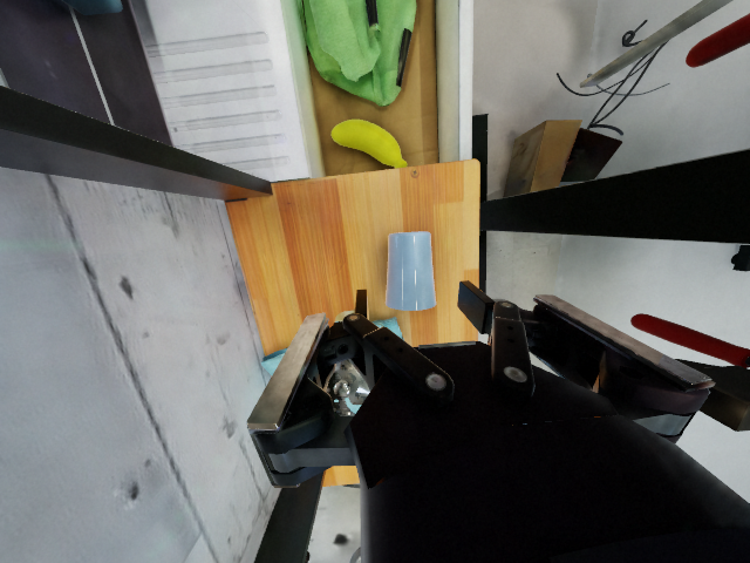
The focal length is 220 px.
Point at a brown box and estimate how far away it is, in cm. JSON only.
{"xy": [540, 144], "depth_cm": 59.5}
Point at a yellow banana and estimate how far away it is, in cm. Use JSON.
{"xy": [347, 133], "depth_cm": 25.2}
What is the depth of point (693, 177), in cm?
22.2
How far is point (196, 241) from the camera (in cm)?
17.4
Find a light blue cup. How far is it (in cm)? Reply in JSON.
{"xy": [409, 282], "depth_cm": 18.8}
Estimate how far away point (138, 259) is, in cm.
13.2
